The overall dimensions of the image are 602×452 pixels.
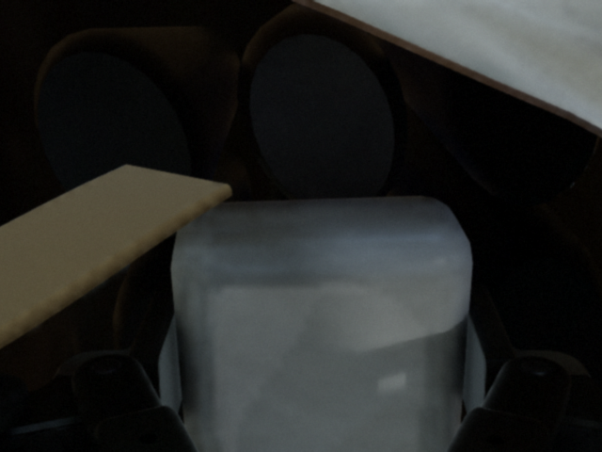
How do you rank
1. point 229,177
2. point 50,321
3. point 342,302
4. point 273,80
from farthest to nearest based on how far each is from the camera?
point 229,177
point 50,321
point 273,80
point 342,302

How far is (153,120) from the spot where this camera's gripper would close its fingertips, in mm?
79

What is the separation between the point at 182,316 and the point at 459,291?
0.054 metres

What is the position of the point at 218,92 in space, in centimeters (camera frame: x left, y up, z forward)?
(3.0, 4.9, 31.3)

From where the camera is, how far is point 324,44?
0.228m

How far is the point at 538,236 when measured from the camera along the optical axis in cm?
24.7

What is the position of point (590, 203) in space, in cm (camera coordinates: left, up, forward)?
(-15.4, 1.2, 44.8)

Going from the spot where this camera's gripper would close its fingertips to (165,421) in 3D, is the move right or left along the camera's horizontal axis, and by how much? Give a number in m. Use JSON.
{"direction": "left", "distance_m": 0.024}

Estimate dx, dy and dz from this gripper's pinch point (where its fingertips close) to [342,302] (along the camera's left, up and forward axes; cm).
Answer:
(-0.3, 0.6, -3.2)

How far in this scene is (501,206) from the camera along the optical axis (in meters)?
0.269

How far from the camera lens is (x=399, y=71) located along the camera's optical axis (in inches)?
13.30

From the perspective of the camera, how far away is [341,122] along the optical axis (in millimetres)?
235

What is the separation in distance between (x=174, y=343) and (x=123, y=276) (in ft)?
0.970

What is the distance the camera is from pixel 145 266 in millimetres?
255

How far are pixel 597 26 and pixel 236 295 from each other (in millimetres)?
81

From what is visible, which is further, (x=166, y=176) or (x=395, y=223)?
(x=395, y=223)

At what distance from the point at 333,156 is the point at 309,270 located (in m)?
0.082

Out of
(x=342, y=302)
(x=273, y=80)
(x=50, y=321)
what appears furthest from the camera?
(x=50, y=321)

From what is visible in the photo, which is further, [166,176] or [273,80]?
[273,80]

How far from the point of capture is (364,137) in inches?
9.27

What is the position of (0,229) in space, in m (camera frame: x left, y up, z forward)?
(0.027, 0.000, 0.078)

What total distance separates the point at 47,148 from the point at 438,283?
12.7cm

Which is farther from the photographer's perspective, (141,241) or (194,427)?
(194,427)

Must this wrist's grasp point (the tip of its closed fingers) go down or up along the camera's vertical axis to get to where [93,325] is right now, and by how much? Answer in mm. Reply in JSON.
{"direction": "down", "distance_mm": 23}

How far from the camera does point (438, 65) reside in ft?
0.797

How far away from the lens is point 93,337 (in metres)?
0.373

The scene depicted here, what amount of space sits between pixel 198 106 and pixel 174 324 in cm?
9.2
